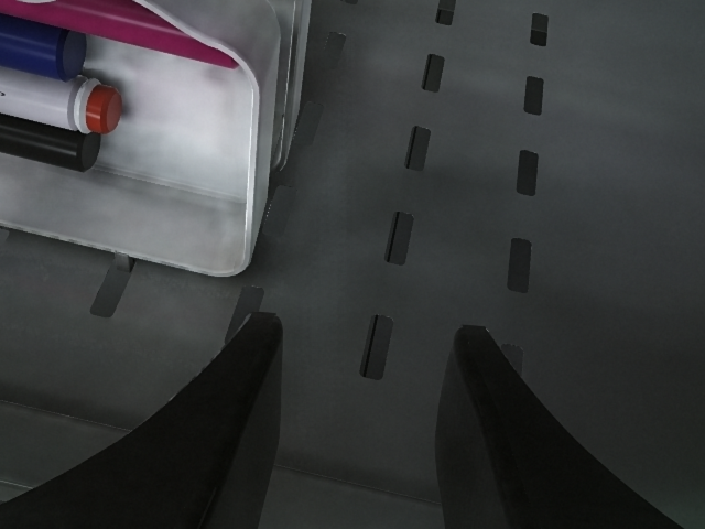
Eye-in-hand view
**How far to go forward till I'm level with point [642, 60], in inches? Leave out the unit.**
8

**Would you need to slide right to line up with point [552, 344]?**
yes

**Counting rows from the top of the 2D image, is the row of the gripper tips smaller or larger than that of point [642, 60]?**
larger

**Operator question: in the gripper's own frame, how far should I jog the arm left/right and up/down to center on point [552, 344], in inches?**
right by 2, down by 2

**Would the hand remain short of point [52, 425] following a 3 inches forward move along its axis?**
no

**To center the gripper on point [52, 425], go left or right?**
left

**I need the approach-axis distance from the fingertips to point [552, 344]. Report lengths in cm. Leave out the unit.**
8

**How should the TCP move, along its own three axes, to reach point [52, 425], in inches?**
left by 3, down by 2, forward by 1

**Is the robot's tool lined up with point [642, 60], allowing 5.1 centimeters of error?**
no

